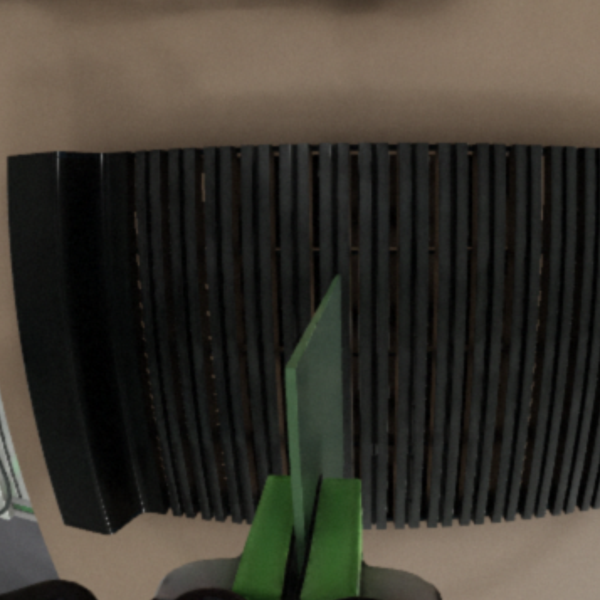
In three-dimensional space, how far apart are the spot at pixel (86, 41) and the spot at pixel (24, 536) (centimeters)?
Close to 186.0 cm.
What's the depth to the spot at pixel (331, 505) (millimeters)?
I'd say 84 mm.
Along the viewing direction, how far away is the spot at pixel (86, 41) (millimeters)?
Approximately 215 mm.
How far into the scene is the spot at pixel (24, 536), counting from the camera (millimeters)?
About 1492 mm from the camera.
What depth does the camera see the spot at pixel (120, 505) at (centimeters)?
Roughly 22.2 cm.
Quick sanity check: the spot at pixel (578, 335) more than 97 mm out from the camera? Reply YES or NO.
YES.
